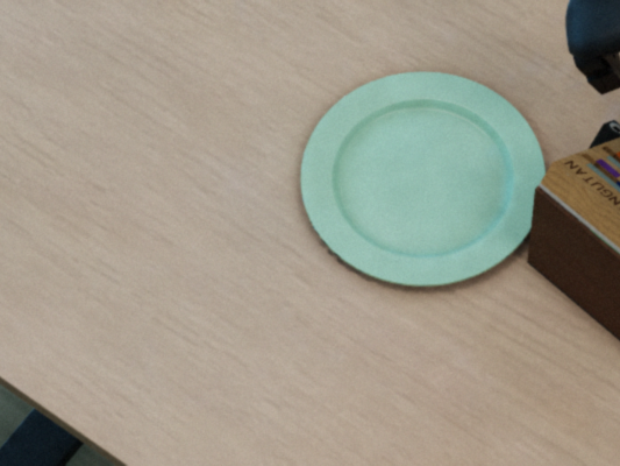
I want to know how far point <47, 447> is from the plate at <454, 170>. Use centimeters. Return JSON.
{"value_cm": 83}

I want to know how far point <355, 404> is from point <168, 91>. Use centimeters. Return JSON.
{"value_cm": 41}

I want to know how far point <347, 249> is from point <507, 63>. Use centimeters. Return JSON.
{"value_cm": 28}

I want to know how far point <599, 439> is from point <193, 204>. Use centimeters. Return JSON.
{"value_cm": 48}

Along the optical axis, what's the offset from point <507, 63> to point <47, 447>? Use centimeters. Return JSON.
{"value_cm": 51}

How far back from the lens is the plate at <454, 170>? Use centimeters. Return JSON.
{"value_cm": 208}

